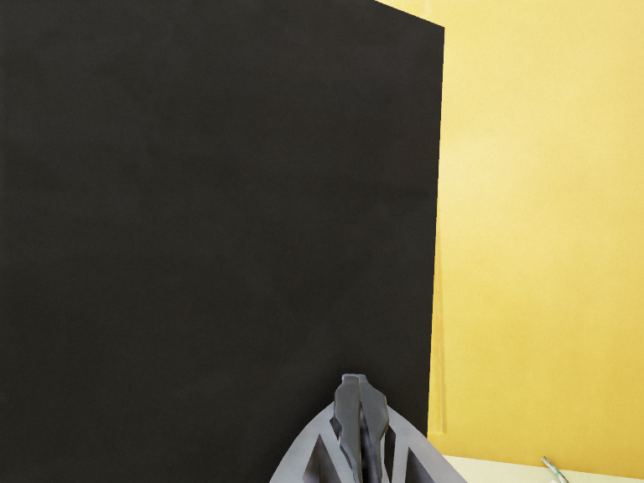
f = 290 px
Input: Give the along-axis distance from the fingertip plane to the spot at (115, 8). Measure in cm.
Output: 0.7 cm.
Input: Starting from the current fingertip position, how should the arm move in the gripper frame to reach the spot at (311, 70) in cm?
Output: Left: 1.1 cm; up: 9.8 cm; forward: 2.5 cm.
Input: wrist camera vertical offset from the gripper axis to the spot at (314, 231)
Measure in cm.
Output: Up: 5.1 cm.
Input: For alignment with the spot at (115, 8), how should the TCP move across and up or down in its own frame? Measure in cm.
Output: Left: 5.6 cm; up: 10.7 cm.
